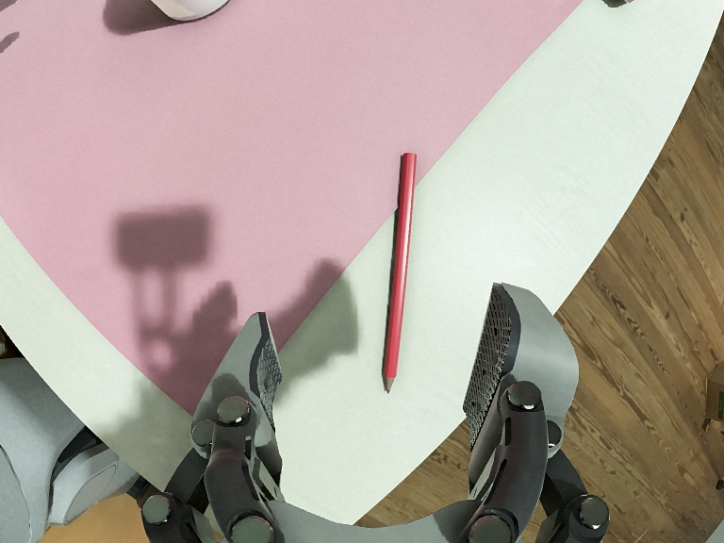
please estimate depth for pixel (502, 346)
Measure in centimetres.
9.1 cm
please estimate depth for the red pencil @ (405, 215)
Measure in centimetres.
22.7 cm
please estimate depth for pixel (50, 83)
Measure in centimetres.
21.6 cm
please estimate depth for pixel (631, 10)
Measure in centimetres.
22.9 cm
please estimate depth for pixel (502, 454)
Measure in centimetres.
6.5 cm
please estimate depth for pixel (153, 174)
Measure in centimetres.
22.7 cm
